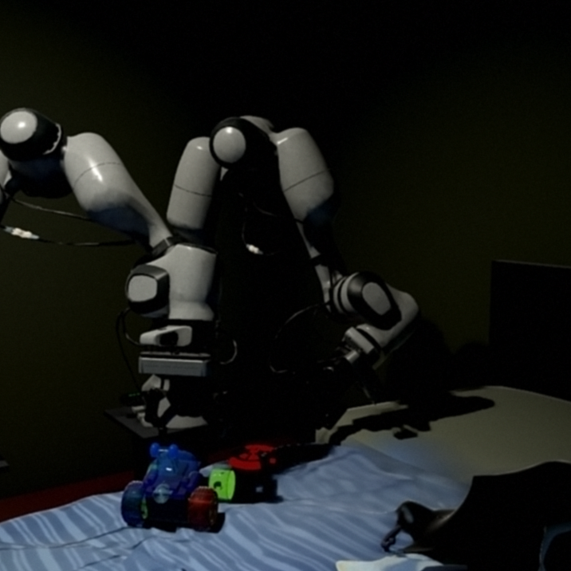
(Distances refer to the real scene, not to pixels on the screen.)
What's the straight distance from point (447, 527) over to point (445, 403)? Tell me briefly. Looks like 0.69 m.
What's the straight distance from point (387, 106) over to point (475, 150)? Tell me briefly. Looks like 0.39 m.
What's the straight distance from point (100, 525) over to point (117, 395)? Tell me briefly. Looks like 1.34 m.
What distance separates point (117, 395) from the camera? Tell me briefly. Depth: 2.49 m.
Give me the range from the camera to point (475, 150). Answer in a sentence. It's about 2.00 m away.
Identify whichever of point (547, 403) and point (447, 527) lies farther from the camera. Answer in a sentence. Point (547, 403) is farther.
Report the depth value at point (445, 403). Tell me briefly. 1.69 m, roughly.
